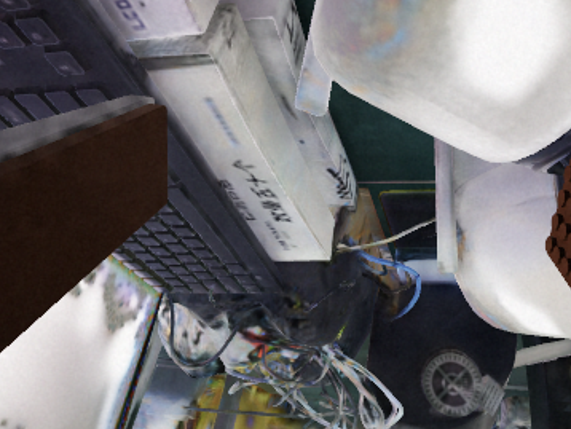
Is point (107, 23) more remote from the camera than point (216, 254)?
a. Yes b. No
b
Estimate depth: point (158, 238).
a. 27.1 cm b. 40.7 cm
b
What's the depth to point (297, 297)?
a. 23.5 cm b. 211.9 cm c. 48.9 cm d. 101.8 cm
c
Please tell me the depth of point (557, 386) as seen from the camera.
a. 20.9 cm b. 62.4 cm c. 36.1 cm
b
